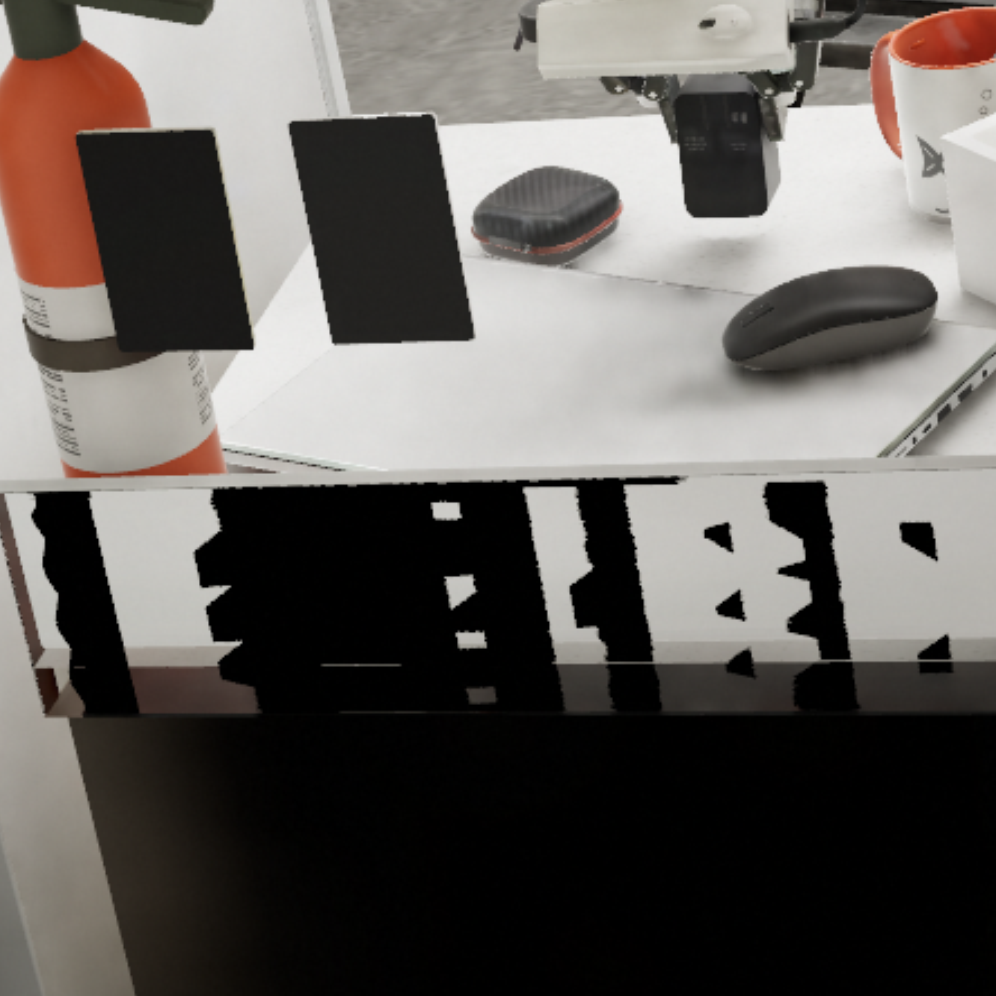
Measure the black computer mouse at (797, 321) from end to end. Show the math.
Actual size ≈ 11.4 cm
Edge pixels: (722, 337), (937, 294)
Apparent size = √((937 - 722)² + (337 - 294)²) = 219 px
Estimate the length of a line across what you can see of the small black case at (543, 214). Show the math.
Actual size ≈ 8.2 cm
Edge pixels: (475, 206), (618, 224)
Apparent size = √((618 - 475)² + (224 - 206)²) = 144 px
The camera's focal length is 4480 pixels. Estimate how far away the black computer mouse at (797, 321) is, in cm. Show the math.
Distance from the camera = focal length · actual size / apparent size = 4480 · 11.4 / 219 = 233.2 cm
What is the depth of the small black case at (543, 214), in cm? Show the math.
Distance from the camera = focal length · actual size / apparent size = 4480 · 8.2 / 144 = 255.1 cm
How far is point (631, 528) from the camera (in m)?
2.113
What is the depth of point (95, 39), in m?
2.511
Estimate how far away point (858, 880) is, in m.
2.174
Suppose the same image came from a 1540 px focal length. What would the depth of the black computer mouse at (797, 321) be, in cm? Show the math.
Distance from the camera = focal length · actual size / apparent size = 1540 · 11.4 / 219 = 80.2 cm
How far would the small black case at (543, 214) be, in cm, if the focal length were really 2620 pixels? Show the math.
Distance from the camera = focal length · actual size / apparent size = 2620 · 8.2 / 144 = 149.2 cm
